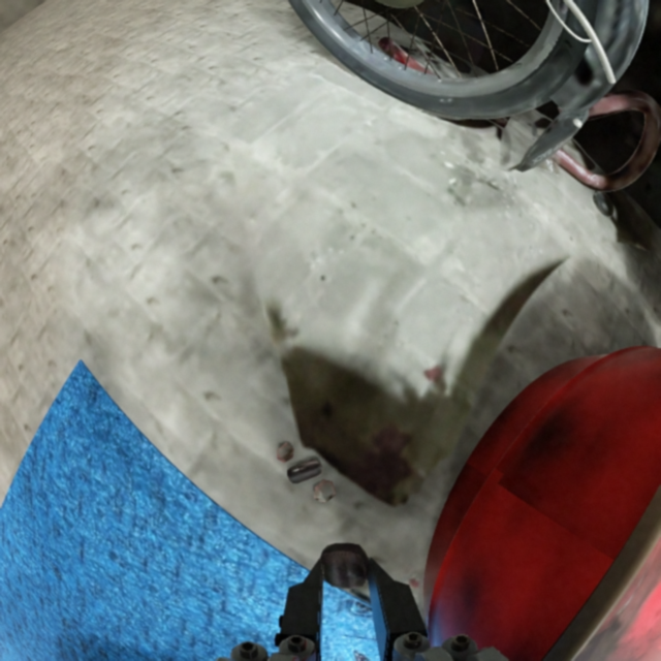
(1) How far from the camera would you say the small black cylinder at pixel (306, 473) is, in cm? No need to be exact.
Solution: 35
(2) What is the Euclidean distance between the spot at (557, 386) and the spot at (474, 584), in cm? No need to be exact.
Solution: 23
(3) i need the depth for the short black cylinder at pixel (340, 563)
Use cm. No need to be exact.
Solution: 11
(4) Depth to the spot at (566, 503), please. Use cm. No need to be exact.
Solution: 17
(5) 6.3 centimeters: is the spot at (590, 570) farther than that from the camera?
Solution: Yep.
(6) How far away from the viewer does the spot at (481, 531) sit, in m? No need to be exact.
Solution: 0.25
